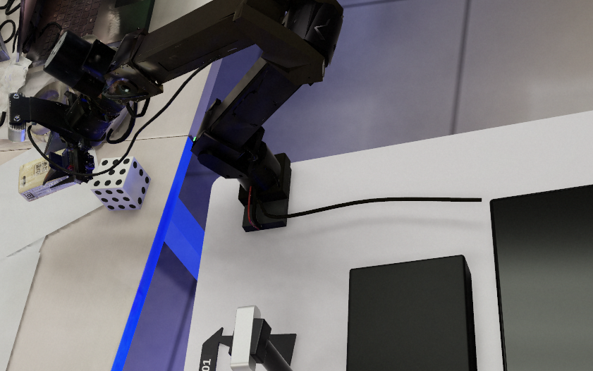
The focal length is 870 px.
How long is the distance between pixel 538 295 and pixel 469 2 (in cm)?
158.0

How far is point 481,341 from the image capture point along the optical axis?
3.274ft

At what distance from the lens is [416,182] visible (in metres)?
1.17

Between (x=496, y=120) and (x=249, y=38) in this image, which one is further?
(x=496, y=120)

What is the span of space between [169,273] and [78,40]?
1.19 m

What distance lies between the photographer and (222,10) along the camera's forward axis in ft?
3.06

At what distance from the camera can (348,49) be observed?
97.38 inches

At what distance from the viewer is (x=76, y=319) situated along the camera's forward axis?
1.22m

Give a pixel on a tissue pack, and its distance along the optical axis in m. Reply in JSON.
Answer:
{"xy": [26, 180], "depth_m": 1.201}

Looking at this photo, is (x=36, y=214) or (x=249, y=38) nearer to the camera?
(x=249, y=38)

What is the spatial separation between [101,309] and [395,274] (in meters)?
0.43

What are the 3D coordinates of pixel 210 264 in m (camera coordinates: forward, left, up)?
(1.202, 0.119, -0.109)

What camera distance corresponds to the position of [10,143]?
151.3 centimetres

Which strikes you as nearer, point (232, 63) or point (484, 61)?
point (484, 61)

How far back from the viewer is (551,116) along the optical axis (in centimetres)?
209.0

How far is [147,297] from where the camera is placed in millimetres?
2183

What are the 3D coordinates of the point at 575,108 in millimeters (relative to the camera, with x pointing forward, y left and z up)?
(2081, -658, 182)

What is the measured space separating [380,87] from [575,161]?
4.167ft
